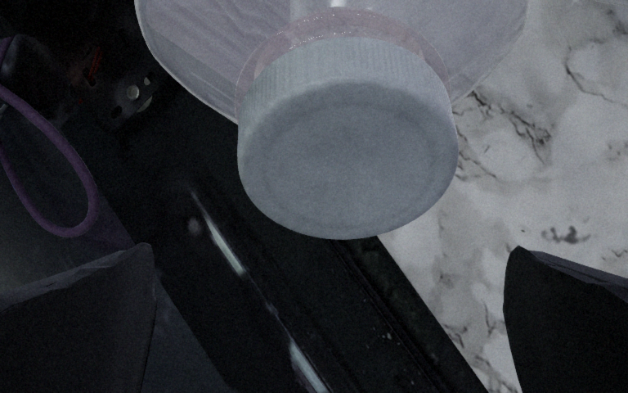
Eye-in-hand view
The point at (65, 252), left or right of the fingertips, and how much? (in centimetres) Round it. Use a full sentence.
The left/right displacement of the point at (65, 252) relative to the tool tip is 20 cm to the left.

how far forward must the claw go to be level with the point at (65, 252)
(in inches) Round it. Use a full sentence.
Along the gripper's pointing direction, the point at (65, 252) lies ahead of the fingertips by 10 in.

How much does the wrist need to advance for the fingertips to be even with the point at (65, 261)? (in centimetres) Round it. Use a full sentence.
The forward offset of the point at (65, 261) from the gripper's fingertips along the gripper's pointing direction is 25 cm.

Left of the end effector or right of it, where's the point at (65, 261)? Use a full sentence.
In this image, the point at (65, 261) sits on the gripper's left.

